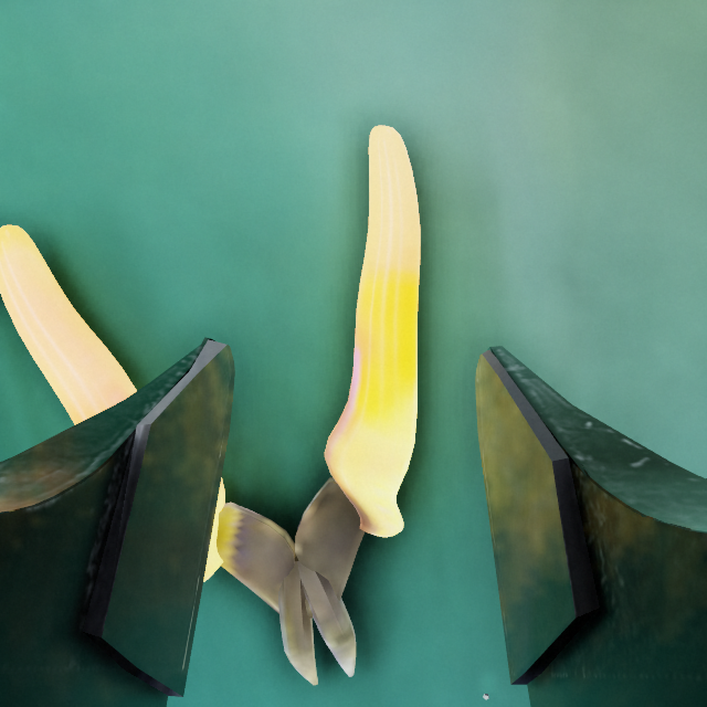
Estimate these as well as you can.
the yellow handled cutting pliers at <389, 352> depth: 158 mm
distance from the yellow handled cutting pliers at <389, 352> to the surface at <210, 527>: 54 mm
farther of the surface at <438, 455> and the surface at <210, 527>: the surface at <438, 455>
